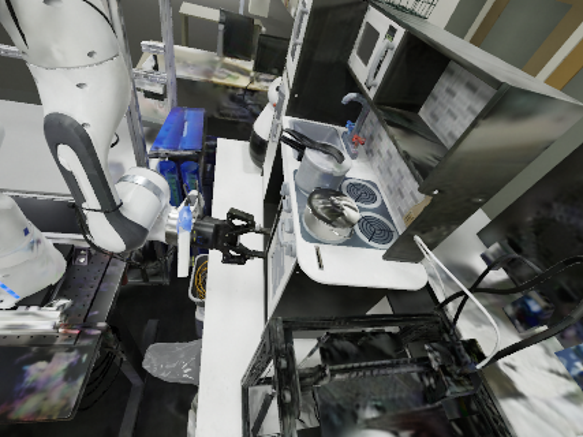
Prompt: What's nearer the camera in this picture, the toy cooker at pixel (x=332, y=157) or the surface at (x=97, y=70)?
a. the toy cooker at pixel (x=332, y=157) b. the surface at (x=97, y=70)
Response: b.

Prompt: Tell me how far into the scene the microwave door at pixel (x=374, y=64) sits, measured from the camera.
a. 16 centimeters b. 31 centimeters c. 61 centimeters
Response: c.

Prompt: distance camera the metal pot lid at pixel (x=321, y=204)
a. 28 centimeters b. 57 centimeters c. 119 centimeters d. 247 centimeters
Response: b.

